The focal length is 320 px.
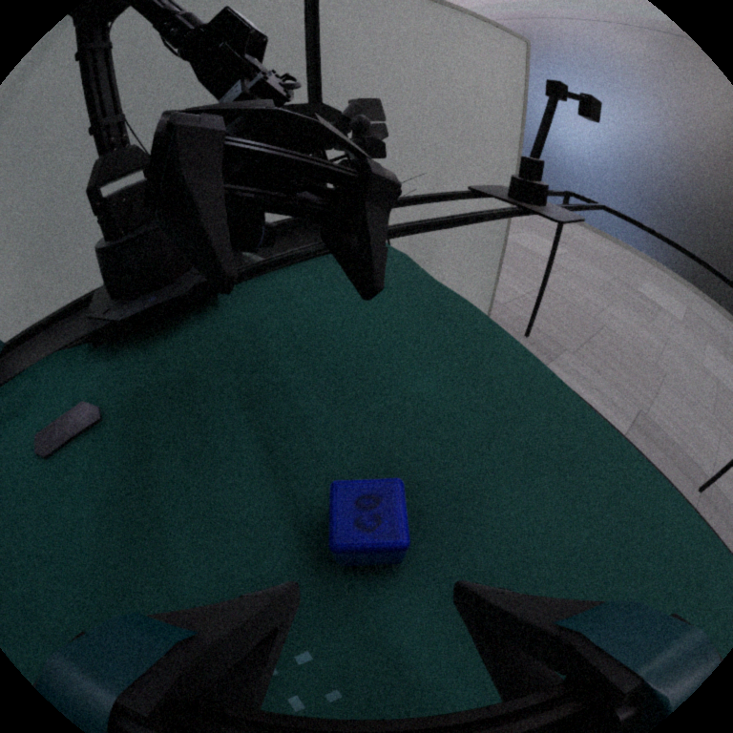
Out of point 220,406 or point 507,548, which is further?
point 220,406

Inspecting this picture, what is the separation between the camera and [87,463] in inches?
7.70

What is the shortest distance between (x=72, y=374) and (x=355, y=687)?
1.402ft

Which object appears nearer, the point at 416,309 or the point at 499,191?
the point at 416,309

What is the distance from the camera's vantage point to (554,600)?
0.063 meters

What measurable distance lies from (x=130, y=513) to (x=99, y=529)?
34 mm

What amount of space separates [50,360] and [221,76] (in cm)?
39.3

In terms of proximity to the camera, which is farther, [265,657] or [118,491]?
[118,491]

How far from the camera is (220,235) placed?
0.105 meters

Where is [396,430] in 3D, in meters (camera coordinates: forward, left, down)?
(0.229, -0.022, 0.047)

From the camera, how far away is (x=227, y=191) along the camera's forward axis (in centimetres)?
14.5

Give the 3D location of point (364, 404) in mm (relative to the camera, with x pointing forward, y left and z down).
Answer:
(248, 2, 30)

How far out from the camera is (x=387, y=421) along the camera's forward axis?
236 millimetres

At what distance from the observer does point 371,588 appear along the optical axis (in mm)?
149

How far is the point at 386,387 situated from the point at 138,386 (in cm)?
24.5

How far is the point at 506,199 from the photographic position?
658mm

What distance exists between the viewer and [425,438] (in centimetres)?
22.4

